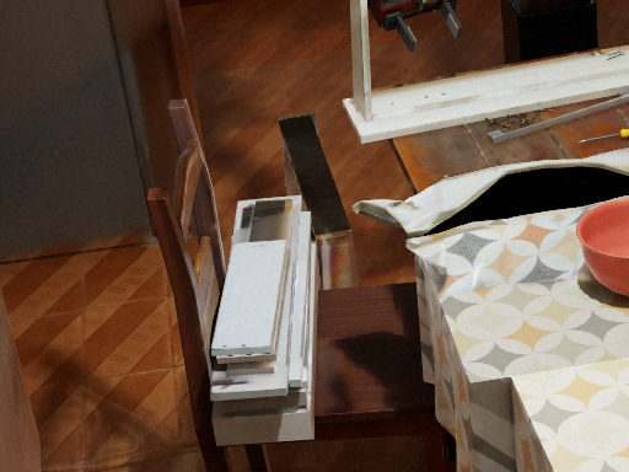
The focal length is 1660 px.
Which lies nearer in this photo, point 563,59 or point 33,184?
point 563,59

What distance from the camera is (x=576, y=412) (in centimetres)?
214.1

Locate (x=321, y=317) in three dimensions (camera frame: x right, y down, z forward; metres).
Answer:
(0.012, 0.148, 3.000)

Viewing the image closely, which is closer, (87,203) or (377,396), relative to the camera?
(377,396)

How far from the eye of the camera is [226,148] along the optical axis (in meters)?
4.73

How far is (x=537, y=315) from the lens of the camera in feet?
7.70

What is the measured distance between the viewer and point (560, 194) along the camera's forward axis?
8.509 feet

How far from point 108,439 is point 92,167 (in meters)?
0.86

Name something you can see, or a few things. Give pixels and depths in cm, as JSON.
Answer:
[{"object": "white board", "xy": [245, 277], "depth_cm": 285.6}]

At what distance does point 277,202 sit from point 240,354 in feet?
1.78

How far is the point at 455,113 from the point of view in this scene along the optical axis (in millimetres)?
2907

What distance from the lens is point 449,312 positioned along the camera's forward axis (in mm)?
2381

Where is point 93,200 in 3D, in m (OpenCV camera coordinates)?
(-0.560, -0.089, 4.216)

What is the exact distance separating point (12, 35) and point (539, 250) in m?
1.90

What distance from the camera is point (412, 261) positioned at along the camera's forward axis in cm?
406.7

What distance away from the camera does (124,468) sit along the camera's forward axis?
3477 millimetres

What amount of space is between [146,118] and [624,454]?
2287mm

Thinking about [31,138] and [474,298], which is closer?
[474,298]
